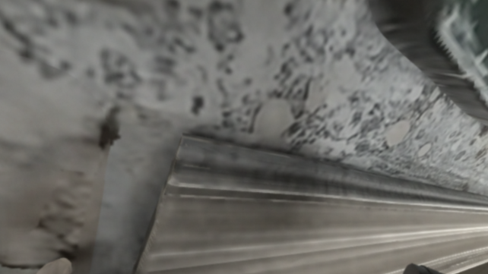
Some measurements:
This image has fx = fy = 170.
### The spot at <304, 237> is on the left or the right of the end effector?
right

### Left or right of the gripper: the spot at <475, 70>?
right

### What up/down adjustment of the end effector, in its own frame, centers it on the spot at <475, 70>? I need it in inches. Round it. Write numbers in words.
three inches up

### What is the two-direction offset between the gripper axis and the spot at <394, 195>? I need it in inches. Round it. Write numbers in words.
four inches to the right / zero inches up

